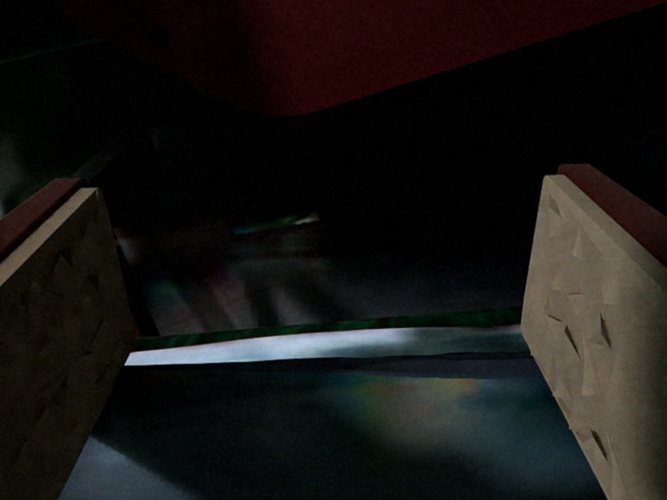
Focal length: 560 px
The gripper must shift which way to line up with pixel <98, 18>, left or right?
Left.
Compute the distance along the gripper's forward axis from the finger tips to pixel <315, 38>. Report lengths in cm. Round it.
32 cm.
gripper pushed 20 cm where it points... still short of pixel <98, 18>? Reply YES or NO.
YES.
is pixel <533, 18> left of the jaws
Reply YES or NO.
NO.
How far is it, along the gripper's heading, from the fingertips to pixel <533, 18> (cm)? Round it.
32 cm.
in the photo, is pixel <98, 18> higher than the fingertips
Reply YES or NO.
YES.
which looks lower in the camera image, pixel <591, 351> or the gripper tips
Pixel <591, 351>.
